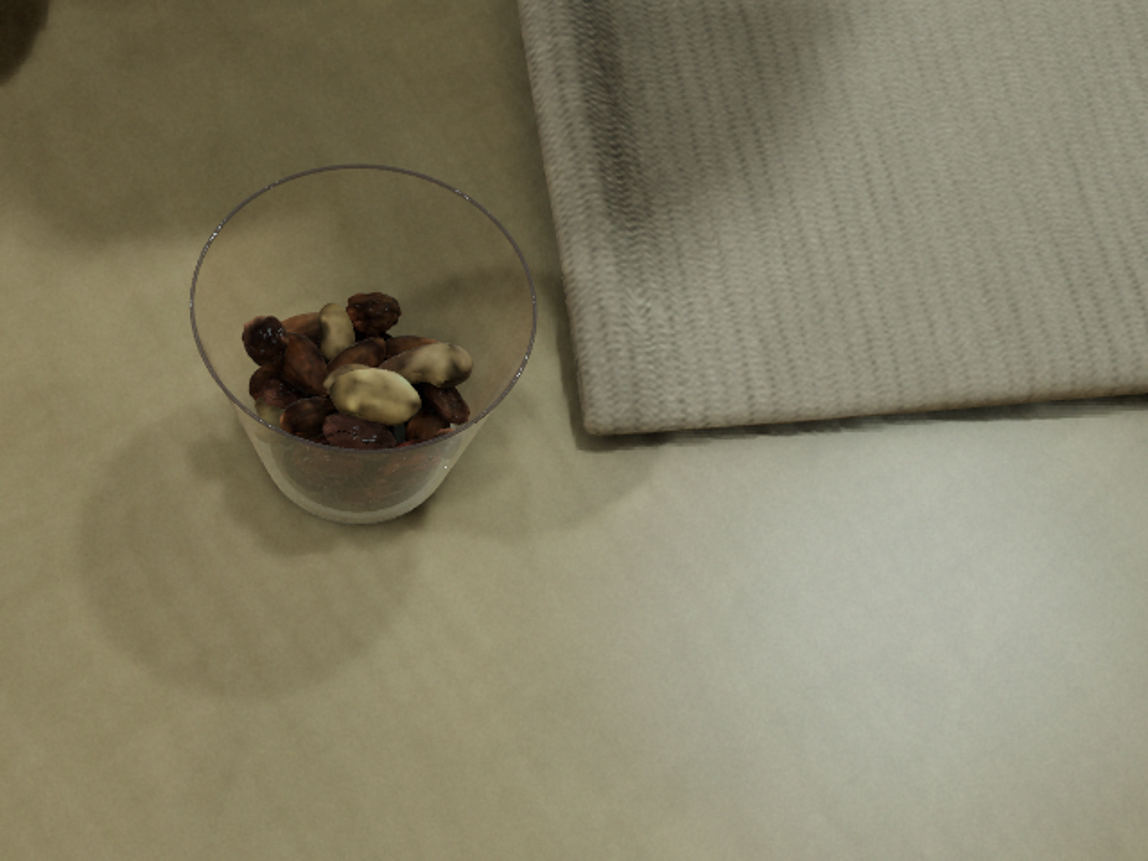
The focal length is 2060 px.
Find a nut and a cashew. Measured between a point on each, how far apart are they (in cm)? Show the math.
Nut: at (359, 390), depth ≈ 54.6 cm
Cashew: at (434, 368), depth ≈ 55.4 cm
Offset in the image plane ≈ 2.0 cm
Depth offset = 55.4 - 54.6 = 0.8 cm
Distance = sqrt(offset in the image plane^2 + depth offset^2) = sqrt(2.0^2 + 0.8^2) = 2.2 cm
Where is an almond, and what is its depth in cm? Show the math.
Location: (305, 359)
Opposite edges: (283, 355), (328, 373)
Apparent span = sqrt((328 - 283)^2 + (373 - 355)^2) = 48 px
Physical span ≈ 1.3 cm
Distance = focal length * physical span / apparent span = 2060 * 1.3 / 48 = 55.8 cm
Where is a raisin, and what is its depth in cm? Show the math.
Location: (268, 339)
Opposite edges: (265, 315), (265, 364)
Apparent span = 364 - 315 = 49 px
Physical span ≈ 1.3 cm
Distance = focal length * physical span / apparent span = 2060 * 1.3 / 49 = 54.7 cm
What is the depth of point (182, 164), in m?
0.62
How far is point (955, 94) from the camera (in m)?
0.66
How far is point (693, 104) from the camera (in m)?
0.65
